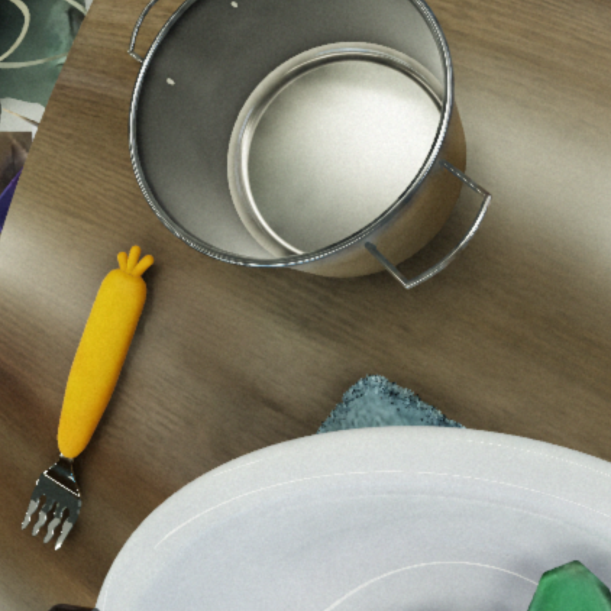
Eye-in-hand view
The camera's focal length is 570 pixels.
- point (380,562)/the fork at (102,338) farther from lens: the fork at (102,338)
- point (38,86)/the silver metal pot at (326,57) farther from lens: point (38,86)
- point (131,529)/point (416,0) farther from lens: point (131,529)
- 3D distance between the silver metal pot at (326,57) and the fork at (102,338): 14.4 centimetres
- depth to point (270,68): 20.9 centimetres
